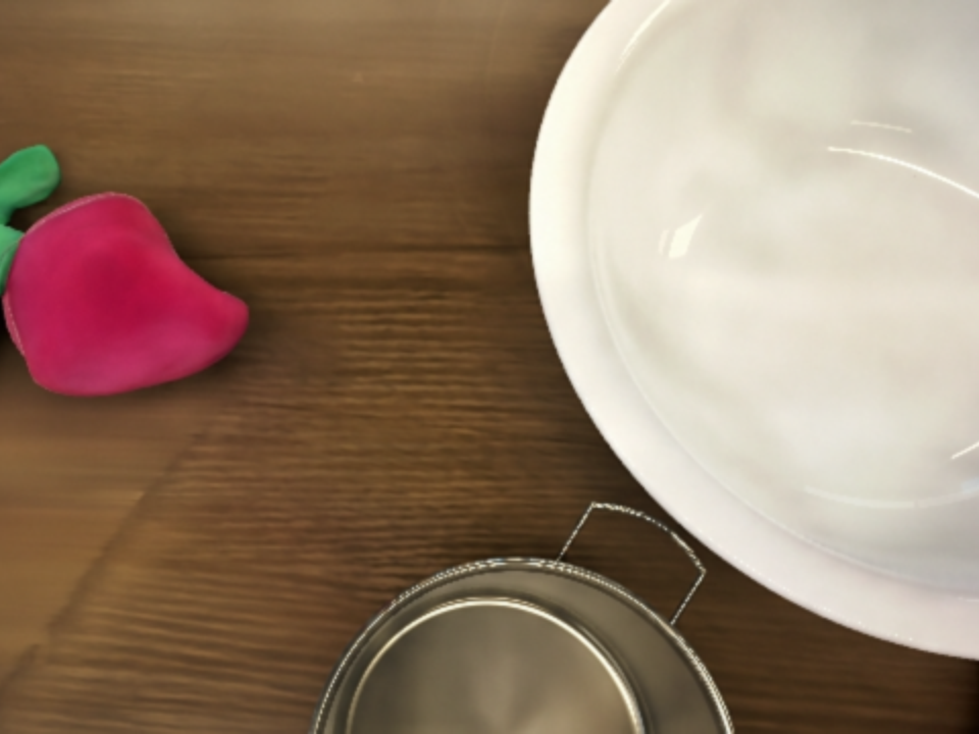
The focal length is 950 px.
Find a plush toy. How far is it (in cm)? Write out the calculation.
Pixel: (107, 294)
Endpoints: (75, 395), (83, 197)
Apparent size = sqrt((83 - 75)^2 + (395 - 197)^2) = 198 px
Actual size: about 6.0 cm
Depth = focal length * actual size / apparent size = 950 * 6.0 / 198 = 28.8 cm
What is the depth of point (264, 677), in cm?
27.8
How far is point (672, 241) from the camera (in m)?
0.306
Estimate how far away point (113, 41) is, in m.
0.342
